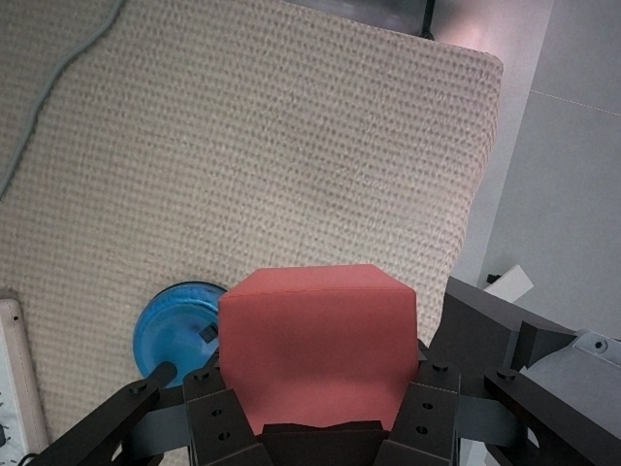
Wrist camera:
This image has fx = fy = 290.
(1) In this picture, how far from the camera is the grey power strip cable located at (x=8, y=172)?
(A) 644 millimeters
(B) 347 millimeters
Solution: B
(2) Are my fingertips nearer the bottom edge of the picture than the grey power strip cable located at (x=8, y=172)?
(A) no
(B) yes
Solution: B
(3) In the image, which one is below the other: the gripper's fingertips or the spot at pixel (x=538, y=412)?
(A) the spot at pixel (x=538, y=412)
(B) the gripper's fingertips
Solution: A
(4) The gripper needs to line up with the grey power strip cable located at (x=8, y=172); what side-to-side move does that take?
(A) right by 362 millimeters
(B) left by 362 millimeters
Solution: B
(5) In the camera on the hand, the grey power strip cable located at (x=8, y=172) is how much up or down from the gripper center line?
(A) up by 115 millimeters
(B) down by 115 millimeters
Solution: A
